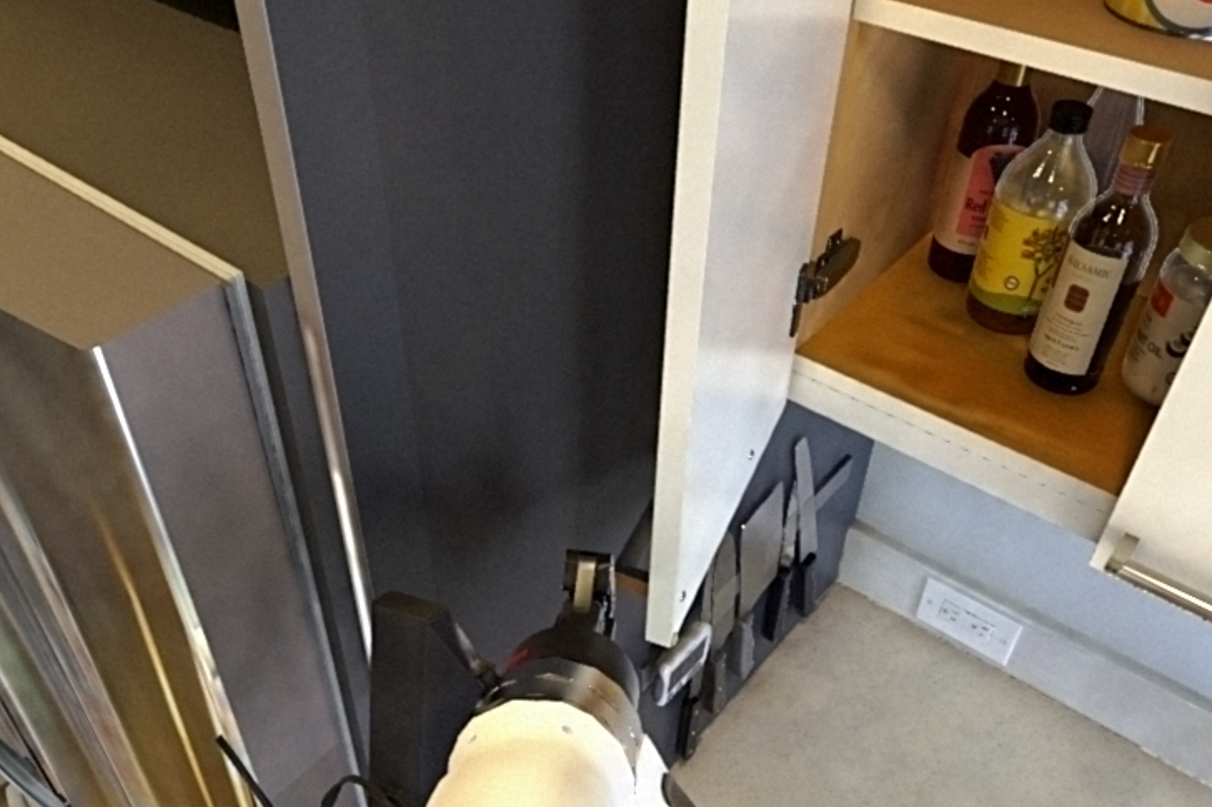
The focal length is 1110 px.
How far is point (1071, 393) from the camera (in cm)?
91.0
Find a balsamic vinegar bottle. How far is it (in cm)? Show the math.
Pixel: (1081, 328)
Edge pixels: (1050, 392), (1156, 126)
Apparent span = sqrt((1156 - 1050)^2 + (392 - 126)^2) = 286 px
True span: about 22.0 cm
Depth = focal length * true span / apparent span = 1110 * 22.0 / 286 = 85.4 cm
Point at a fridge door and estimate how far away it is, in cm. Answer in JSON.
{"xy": [62, 511], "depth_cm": 61.3}
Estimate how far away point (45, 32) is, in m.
0.767
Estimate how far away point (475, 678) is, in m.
0.560
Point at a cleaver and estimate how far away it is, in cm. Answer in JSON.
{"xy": [766, 529], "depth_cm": 114.6}
